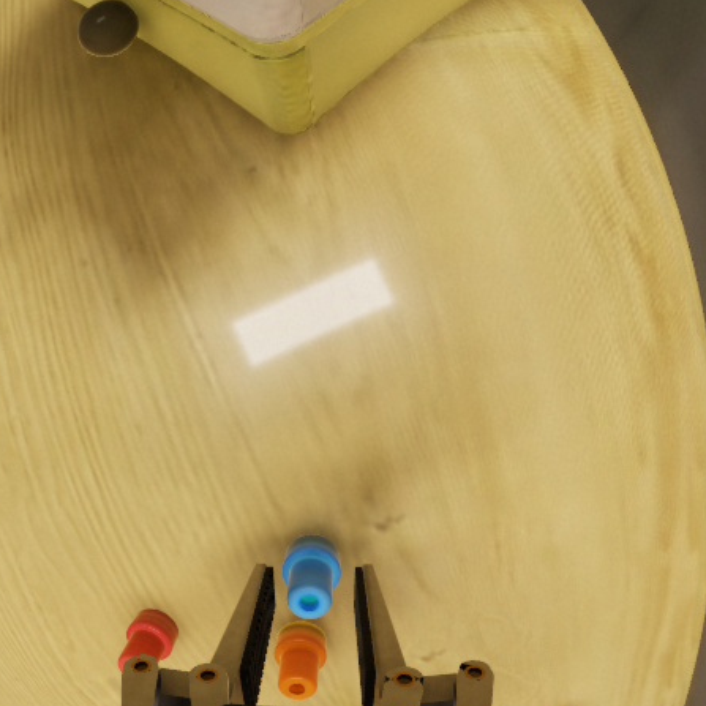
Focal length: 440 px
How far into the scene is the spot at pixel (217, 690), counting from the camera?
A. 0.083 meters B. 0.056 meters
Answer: A. 0.083 meters
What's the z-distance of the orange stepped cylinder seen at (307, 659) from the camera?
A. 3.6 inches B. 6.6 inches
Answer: B. 6.6 inches
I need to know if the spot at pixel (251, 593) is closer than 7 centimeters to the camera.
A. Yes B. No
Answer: B. No
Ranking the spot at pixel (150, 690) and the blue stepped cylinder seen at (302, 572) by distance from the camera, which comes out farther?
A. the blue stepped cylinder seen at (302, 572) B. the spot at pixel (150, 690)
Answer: A. the blue stepped cylinder seen at (302, 572)
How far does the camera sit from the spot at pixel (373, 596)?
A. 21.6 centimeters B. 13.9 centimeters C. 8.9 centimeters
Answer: B. 13.9 centimeters
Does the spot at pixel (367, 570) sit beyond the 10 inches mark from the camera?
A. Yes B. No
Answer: B. No
